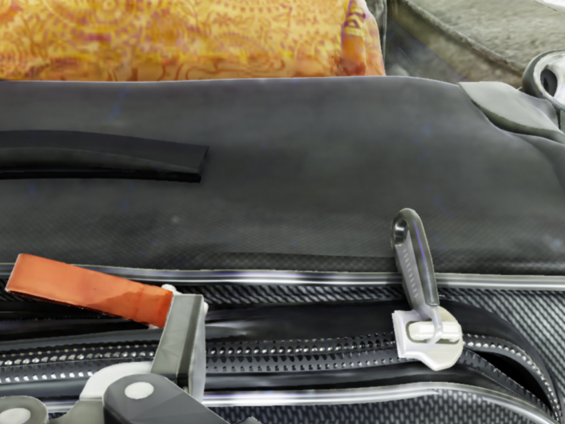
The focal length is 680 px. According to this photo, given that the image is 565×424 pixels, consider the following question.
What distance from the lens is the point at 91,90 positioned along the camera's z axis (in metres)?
0.352

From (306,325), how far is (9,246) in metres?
0.095

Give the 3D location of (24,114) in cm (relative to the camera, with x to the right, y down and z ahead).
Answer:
(-12.3, -4.6, 32.1)

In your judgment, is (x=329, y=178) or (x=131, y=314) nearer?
(x=131, y=314)

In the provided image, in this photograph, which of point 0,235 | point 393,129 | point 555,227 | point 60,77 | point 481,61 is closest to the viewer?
point 0,235

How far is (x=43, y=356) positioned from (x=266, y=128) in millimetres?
156

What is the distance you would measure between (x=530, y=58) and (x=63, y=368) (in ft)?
1.300

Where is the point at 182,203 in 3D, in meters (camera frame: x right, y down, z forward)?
(-0.036, -0.003, 0.242)

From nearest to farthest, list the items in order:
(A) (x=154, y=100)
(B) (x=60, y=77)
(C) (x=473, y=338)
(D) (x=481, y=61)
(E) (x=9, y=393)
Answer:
(E) (x=9, y=393) < (C) (x=473, y=338) < (A) (x=154, y=100) < (B) (x=60, y=77) < (D) (x=481, y=61)

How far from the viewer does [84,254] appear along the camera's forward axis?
8.18 inches

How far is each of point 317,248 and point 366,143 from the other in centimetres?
9.1

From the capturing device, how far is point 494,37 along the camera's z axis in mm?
505

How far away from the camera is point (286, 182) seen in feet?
0.856

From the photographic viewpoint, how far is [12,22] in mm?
366

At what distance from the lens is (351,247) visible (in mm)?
215

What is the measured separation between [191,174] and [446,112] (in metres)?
0.141

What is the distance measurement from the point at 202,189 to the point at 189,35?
0.504 ft

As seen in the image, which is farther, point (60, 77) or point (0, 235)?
point (60, 77)

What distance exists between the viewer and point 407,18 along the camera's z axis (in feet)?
2.030

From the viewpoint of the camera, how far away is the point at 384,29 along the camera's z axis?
0.554 metres

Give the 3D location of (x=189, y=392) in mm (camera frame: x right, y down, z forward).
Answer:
(-17, 32, 122)

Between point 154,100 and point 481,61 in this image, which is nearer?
point 154,100

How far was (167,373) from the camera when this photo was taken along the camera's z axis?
0.393ft
